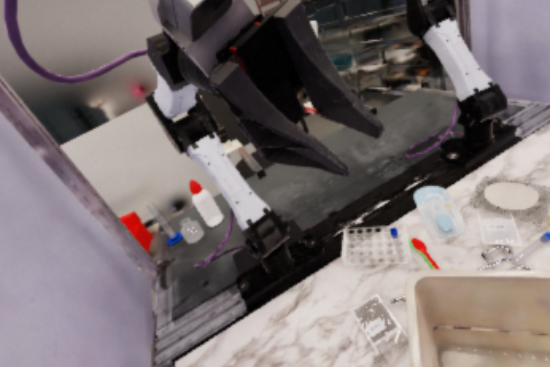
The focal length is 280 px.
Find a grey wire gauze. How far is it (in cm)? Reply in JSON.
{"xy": [506, 196], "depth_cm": 58.1}
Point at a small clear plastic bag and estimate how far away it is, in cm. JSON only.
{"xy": [490, 229], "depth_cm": 53.6}
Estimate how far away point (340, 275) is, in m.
0.58
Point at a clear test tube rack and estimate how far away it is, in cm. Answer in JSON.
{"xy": [383, 240], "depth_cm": 57.2}
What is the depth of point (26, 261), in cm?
40.6
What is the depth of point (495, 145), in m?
0.72
